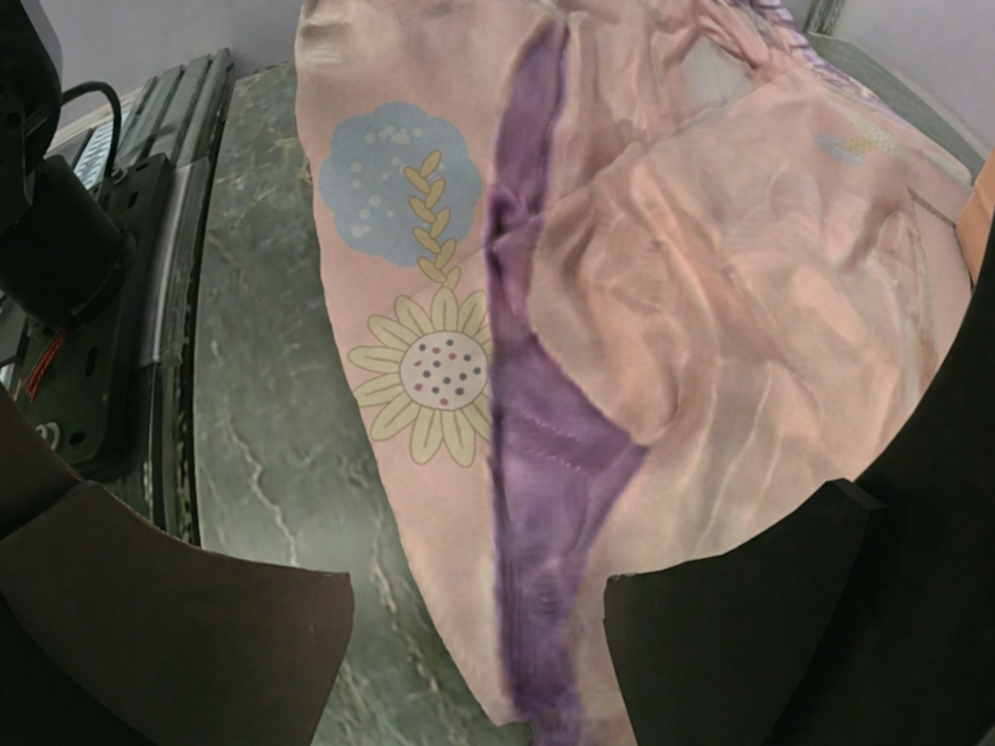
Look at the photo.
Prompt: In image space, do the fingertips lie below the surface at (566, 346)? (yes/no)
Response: Yes.

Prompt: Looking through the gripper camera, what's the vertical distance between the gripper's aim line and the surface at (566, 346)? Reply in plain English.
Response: Offset is 0.031m up.

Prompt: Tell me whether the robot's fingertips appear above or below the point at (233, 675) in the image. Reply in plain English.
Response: In the image, the robot's fingertips are above the point at (233, 675).

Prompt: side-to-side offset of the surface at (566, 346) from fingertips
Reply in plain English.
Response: Should be 0.030m right.

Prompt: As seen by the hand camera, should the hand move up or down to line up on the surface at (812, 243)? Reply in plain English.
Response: The answer is up.

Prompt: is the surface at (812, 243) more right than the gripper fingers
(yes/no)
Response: Yes.

